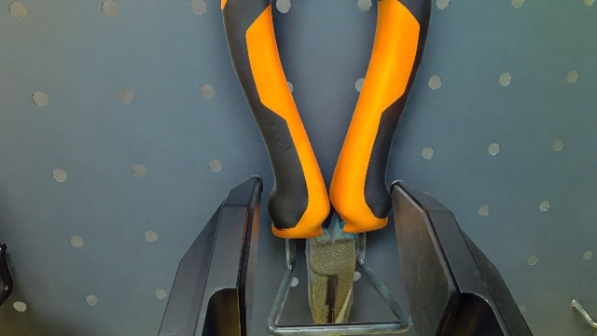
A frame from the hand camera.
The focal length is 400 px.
* **range to point (x=191, y=74):** 0.124 meters
* **nearer of point (x=530, y=296) and point (x=445, y=311):** Point (x=445, y=311)
* **range point (x=588, y=231) to point (x=392, y=133):** 0.107 meters
